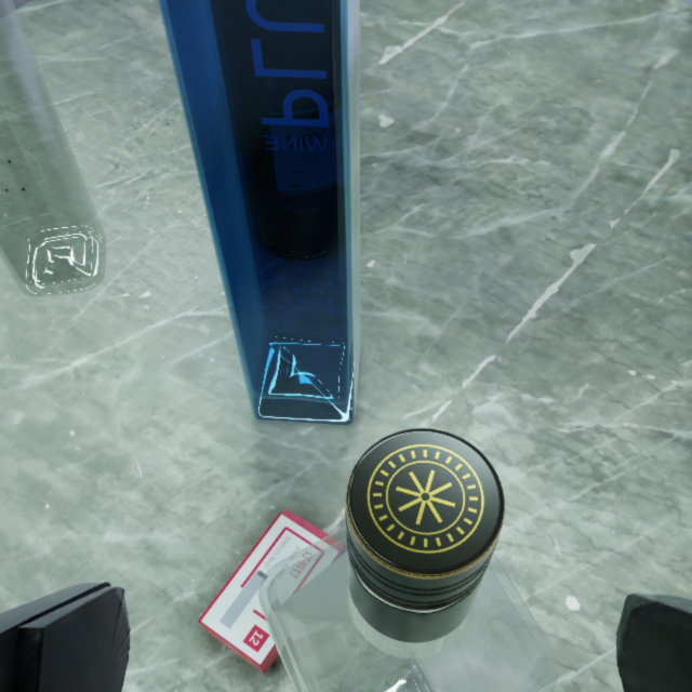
Q: Need the left-right offset of the blue square bottle at column 260, row 98 wrt the fingertips. Answer in millimeters.
A: Left by 33 millimetres
Q: How far to go forward till I'm level with the spot at pixel column 513, row 465, in millimeters?
A: 267 millimetres
Q: how far left-right is the spot at pixel column 396, row 347 relative to the hand
Answer in millimeters.
A: Right by 26 millimetres
Q: How far does the blue square bottle at column 260, row 98 lie from the point of view of this shot, in millimeters?
A: 278 millimetres
Q: On which side, left or right, of the fingers is the spot at pixel column 513, row 465?
A: Right
Q: The gripper needs to line up with the spot at pixel column 55, row 501; what side-to-side move does that take, in millimeters?
A: Left by 162 millimetres
Q: Still short of the spot at pixel column 396, row 347 after the jaws advance 800 millimetres straight ahead? Yes or no?
A: No
